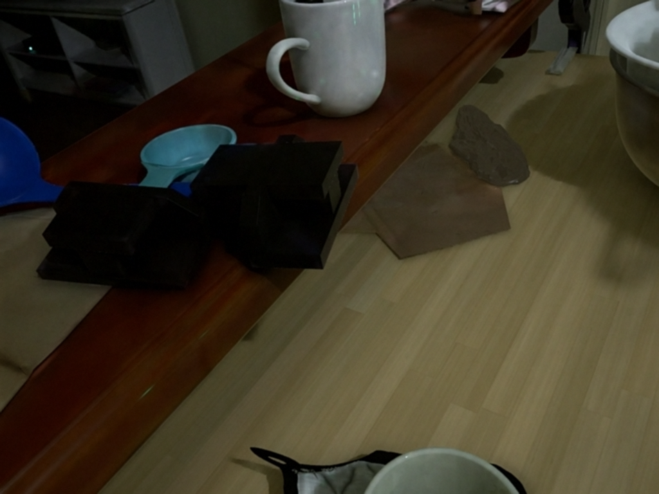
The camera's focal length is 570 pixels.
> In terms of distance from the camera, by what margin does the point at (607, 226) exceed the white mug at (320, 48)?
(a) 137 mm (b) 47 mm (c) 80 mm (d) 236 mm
(a) 137 mm
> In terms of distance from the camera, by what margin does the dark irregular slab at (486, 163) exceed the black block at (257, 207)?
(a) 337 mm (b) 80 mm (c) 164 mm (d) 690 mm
(a) 337 mm
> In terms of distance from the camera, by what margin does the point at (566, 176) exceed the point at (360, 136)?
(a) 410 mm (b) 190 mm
(b) 190 mm
